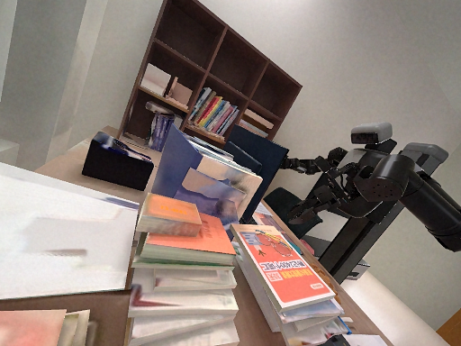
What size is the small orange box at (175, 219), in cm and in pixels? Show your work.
Physical span ≈ 12.4 cm
Edge pixels: (141, 211), (201, 226)
Span in pixels = √((201 − 141)² + (226 − 211)²) = 62 px
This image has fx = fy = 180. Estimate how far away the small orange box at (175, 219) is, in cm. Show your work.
Depth = focal length × physical span ÷ span in pixels = 180 × 12.4 ÷ 62 = 36.0 cm
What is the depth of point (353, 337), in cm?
56.3
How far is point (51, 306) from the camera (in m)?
0.219
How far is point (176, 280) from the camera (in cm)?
35.1
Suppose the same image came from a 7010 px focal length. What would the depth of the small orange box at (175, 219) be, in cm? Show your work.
Depth = focal length × physical span ÷ span in pixels = 7010 × 12.4 ÷ 62 = 1402.0 cm
